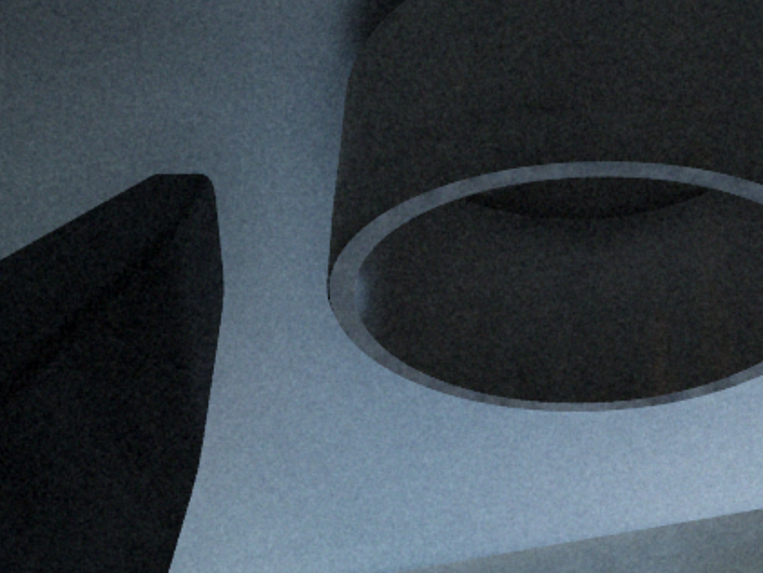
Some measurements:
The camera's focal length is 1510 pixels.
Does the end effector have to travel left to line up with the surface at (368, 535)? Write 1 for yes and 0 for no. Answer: 1
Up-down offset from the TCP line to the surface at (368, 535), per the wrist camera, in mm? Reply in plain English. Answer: Jog 90 millimeters down.
